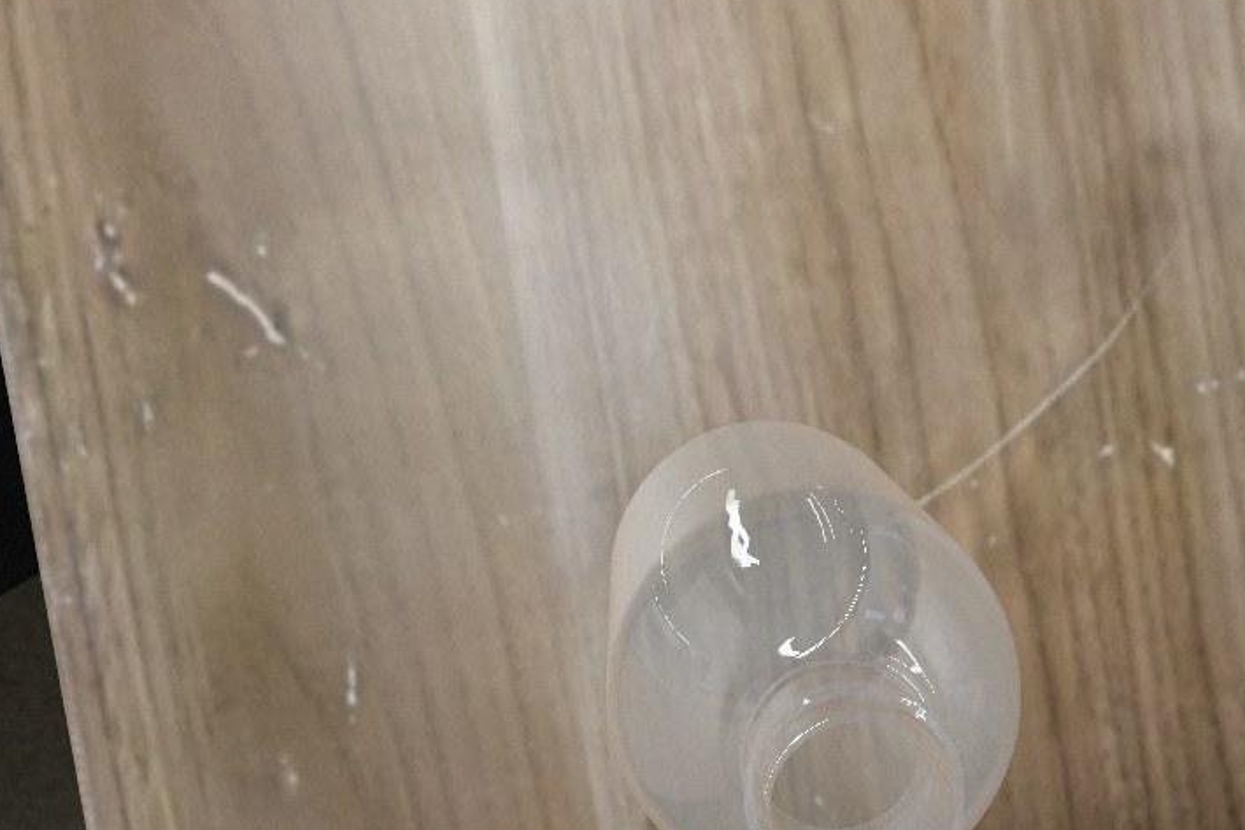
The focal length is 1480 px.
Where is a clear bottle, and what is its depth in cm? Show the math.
Location: (809, 657)
Edges: (607, 657), (1020, 675)
Apparent size = sqrt((1020 - 607)^2 + (675 - 657)^2) = 413 px
Physical size: about 5.9 cm
Depth = focal length * physical size / apparent size = 1480 * 5.9 / 413 = 21.1 cm
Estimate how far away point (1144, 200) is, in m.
0.310
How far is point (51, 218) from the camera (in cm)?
30.7
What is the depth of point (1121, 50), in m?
0.308
